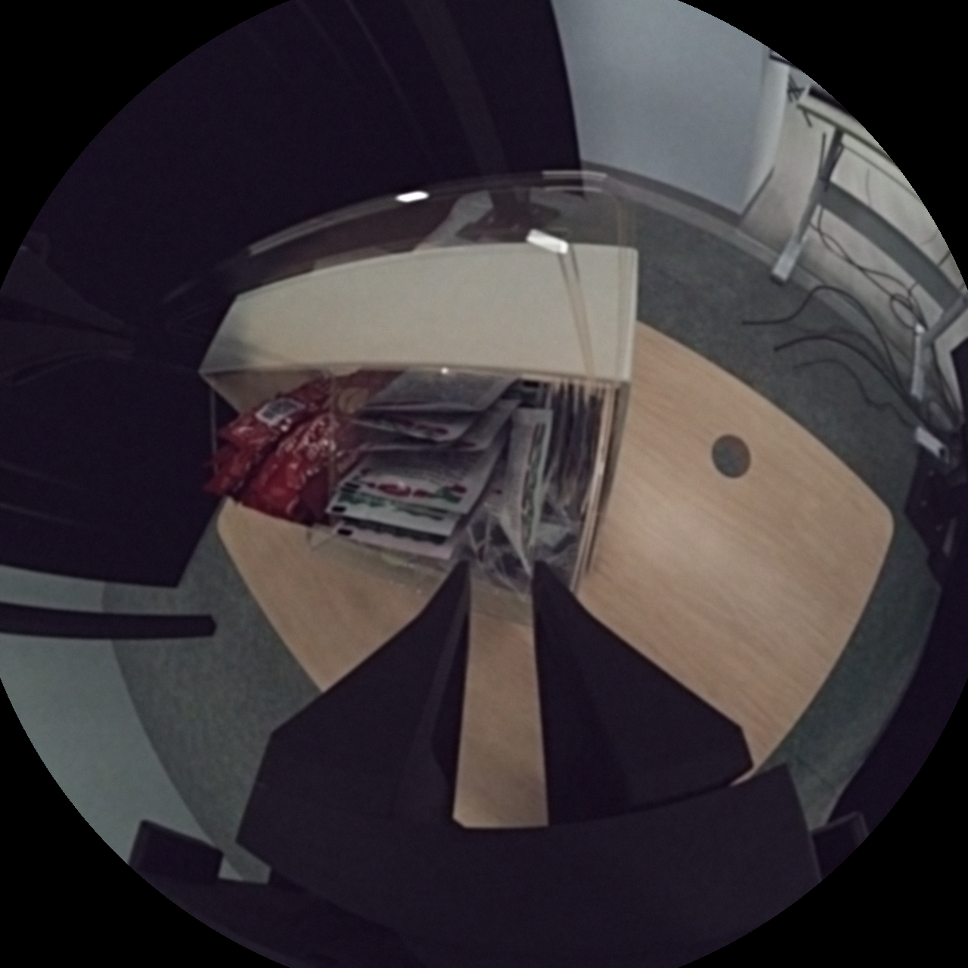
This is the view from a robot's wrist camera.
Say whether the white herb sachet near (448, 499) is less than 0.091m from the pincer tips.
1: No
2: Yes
2
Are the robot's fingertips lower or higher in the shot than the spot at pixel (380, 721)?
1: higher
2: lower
1
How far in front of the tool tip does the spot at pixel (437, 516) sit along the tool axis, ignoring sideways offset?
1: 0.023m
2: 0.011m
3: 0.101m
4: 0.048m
4
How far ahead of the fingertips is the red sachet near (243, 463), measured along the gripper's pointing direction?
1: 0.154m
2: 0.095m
2
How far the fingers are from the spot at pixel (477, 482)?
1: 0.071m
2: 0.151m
1
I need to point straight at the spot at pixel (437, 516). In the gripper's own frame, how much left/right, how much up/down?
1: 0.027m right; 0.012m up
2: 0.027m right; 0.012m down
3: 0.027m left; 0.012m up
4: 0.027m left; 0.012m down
4
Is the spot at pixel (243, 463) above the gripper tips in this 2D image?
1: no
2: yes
2
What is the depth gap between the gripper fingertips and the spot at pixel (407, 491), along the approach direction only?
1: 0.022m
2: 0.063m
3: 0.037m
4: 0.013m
2
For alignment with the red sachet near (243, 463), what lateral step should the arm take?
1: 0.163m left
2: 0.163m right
1
